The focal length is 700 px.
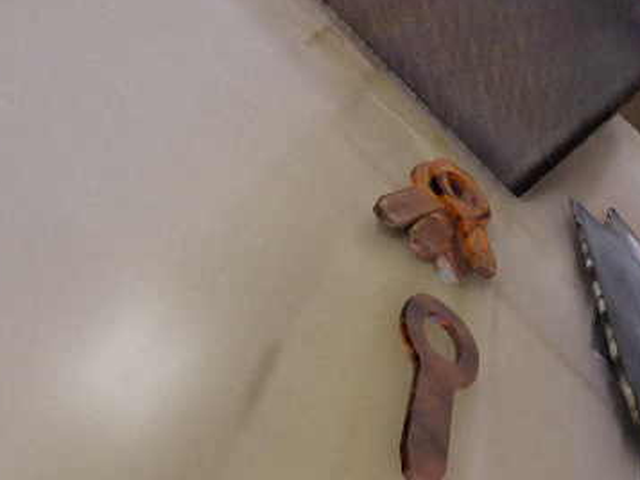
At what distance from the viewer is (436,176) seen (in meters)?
0.18

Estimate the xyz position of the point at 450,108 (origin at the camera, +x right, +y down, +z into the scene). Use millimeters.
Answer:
(45, -45, 243)

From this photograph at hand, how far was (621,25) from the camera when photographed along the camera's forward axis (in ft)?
0.70

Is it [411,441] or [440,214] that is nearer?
[411,441]

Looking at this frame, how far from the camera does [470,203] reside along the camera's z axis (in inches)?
7.43

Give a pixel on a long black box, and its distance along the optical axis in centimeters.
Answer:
(520, 56), 22.9 centimeters

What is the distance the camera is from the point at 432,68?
242mm

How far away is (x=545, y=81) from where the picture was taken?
0.745 feet

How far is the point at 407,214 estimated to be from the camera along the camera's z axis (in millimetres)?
160

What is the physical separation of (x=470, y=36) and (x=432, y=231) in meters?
0.10

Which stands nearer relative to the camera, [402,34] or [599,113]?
[599,113]

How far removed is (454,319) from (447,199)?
1.50 inches

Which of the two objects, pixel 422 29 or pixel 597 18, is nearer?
pixel 597 18

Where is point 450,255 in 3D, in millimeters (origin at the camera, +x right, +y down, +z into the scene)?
(32, 4, 170)

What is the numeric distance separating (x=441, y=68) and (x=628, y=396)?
0.13 m

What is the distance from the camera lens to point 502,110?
0.772 ft

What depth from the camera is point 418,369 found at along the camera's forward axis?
127 mm
